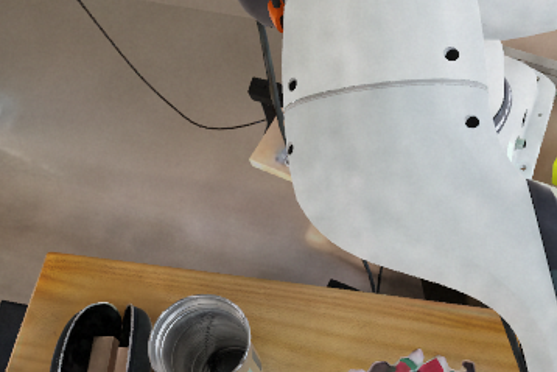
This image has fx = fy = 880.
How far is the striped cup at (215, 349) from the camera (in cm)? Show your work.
Actual size: about 11.9 cm
Endpoints: (155, 323), (262, 370)
Apparent size = sqrt((262 - 155)^2 + (370 - 323)^2) = 117 px
Distance = focal length * actual size / apparent size = 880 * 11.9 / 117 = 89.5 cm
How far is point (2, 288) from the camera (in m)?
2.206
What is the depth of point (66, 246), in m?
2.200
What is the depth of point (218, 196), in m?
2.128
